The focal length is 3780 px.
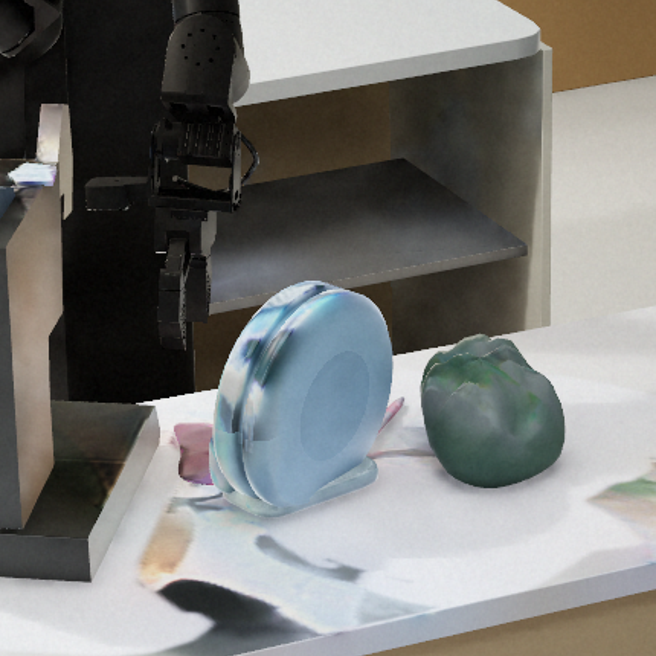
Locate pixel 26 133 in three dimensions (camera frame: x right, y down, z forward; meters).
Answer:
(-0.377, -0.243, 4.714)

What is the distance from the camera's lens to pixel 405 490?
4.176 meters

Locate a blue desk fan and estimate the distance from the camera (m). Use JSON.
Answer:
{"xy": [284, 374], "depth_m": 4.017}

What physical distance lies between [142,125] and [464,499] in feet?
2.872

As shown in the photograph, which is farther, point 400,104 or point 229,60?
point 400,104

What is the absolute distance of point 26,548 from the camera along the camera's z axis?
13.006 ft

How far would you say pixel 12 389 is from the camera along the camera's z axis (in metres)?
3.901

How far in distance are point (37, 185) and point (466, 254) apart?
1.903m

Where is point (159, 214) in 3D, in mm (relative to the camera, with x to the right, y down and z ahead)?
(-188, -127, 4218)

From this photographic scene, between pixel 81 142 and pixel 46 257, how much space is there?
77.4 centimetres

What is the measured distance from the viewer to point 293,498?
410.0 cm

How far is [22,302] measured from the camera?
391.7cm

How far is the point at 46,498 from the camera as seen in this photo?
13.257ft

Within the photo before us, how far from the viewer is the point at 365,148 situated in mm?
6254

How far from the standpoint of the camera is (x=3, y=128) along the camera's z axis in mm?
4701

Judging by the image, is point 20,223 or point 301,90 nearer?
point 20,223

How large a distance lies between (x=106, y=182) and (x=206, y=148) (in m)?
0.132

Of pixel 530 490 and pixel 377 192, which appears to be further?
pixel 377 192
